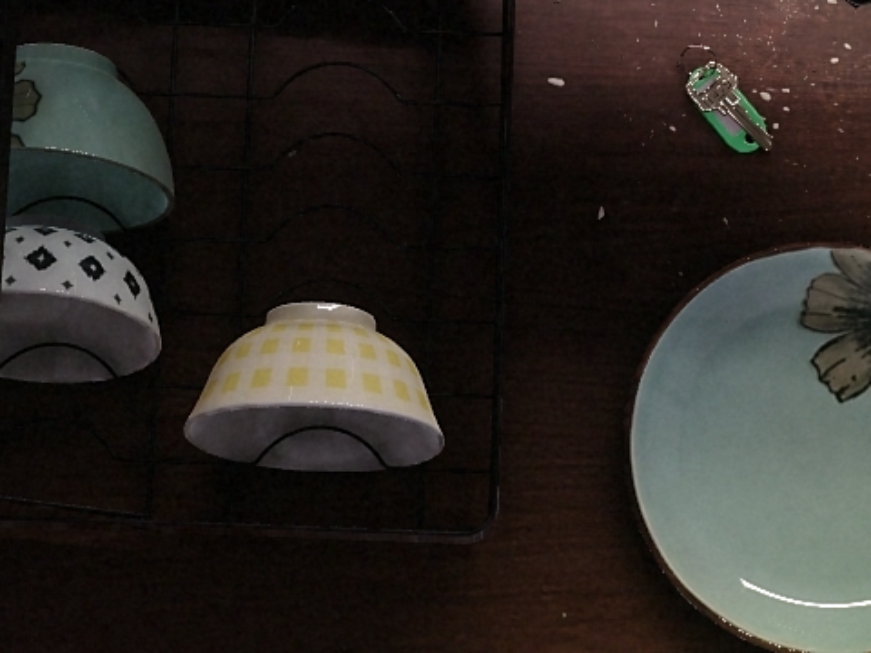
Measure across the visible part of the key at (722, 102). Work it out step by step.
Physical span ≈ 2.2 cm
Opposite edges: (704, 117), (738, 90)
Span in pixels = √((738 - 704)² + (117 - 90)²) = 43 px
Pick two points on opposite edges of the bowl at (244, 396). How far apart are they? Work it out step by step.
Physical span ≈ 9.5 cm
Opposite edges: (208, 380), (424, 386)
Span in pixels = √((424 - 208)² + (386 - 380)²) = 216 px
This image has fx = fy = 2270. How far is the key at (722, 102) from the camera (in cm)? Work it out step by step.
Depth = focal length × physical span / span in pixels = 2270 × 2.2 / 43 = 116.1 cm
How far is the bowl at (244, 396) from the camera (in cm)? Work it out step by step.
Depth = focal length × physical span / span in pixels = 2270 × 9.5 / 216 = 99.8 cm
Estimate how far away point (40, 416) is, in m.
1.074
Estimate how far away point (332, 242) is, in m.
1.099
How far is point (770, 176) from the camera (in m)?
1.123
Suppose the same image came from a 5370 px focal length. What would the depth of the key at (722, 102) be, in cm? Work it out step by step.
Depth = focal length × physical span / span in pixels = 5370 × 2.2 / 43 = 274.7 cm
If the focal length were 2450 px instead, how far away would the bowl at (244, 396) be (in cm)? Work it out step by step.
Depth = focal length × physical span / span in pixels = 2450 × 9.5 / 216 = 107.8 cm
